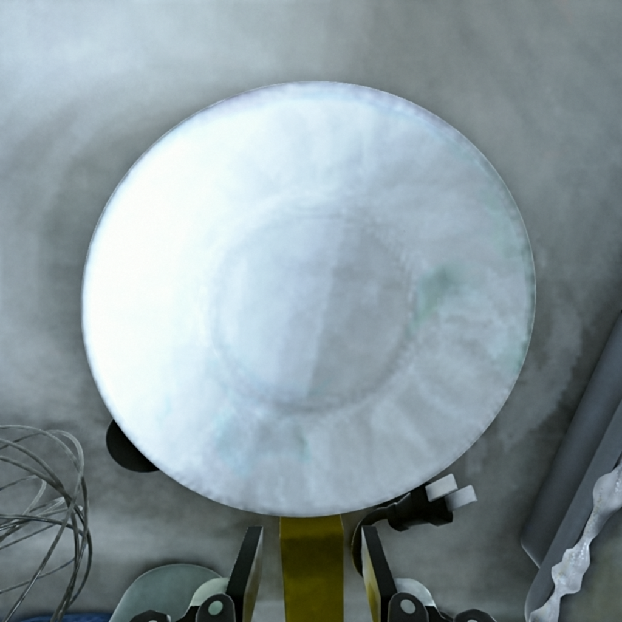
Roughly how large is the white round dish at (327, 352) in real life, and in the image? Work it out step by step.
True span ≈ 13.6 cm
Opposite edges: (80, 299), (535, 299)
Span in pixels = 535 - 80 = 455 px
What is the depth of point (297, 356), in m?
0.120
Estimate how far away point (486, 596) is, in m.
0.176
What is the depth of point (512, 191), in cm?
11.8
